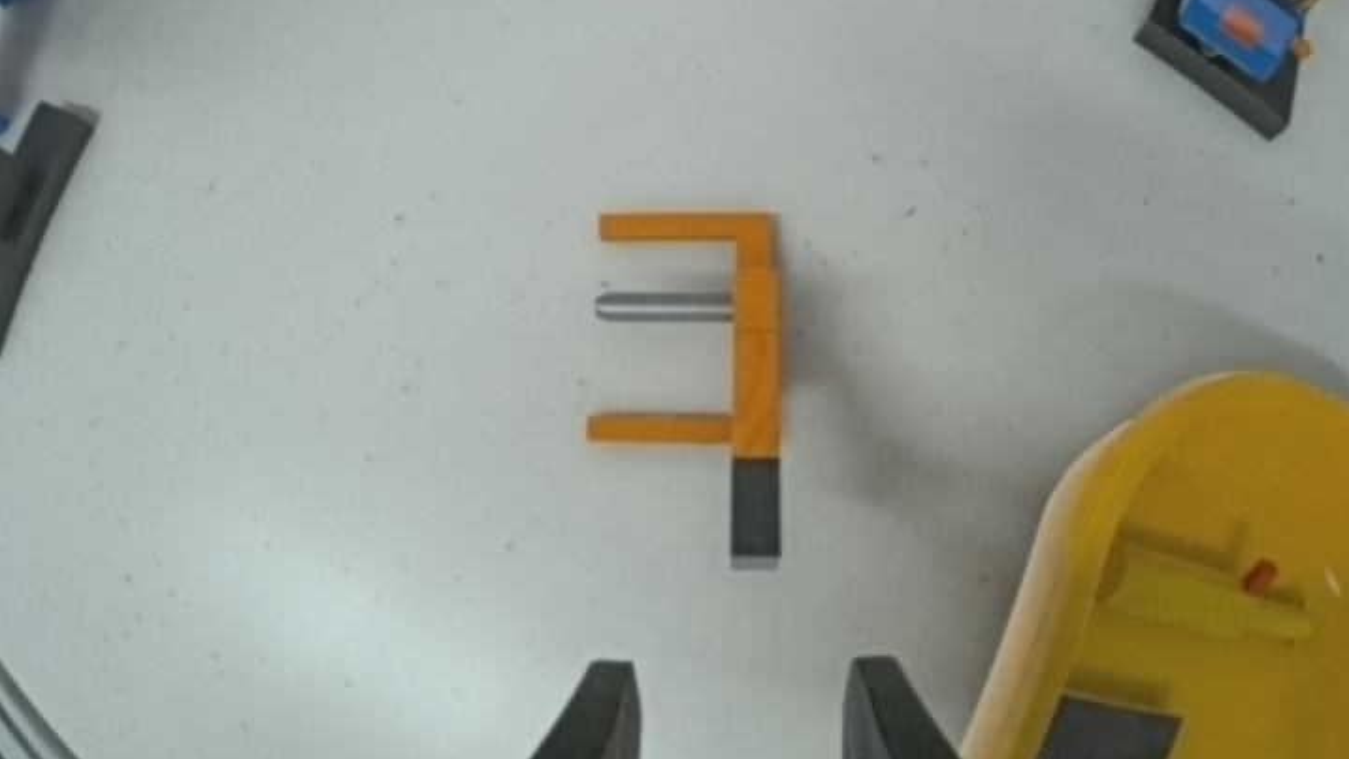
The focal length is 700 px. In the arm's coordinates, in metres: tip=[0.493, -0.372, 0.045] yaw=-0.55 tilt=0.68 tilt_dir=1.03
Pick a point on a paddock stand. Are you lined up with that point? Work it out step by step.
Paddock stand: pixel (756, 324)
Where the gripper would land, going straight down: (742, 599)
Error right in the image ~ 0.004 m
Error up in the image ~ 0.067 m
Image right, in the arm's axes = (cos(yaw), sin(yaw)) = (cos(-0.55), sin(-0.55)) = (0.853, -0.523)
Image up, in the arm's axes = (-sin(yaw), cos(yaw)) = (0.523, 0.853)
Move = error right * image right + error up * image up = 0.004 * (0.853, -0.523) + 0.067 * (0.523, 0.853) = (0.038, 0.055) m
Goal = tip + move = (0.493, -0.372) + (0.038, 0.055) = (0.531, -0.317) m
Length of the move = sqrt(0.038**2 + 0.055**2) = 0.067 m
Lined up (within 0.02 m)? 0.067 >= 0.02, so no
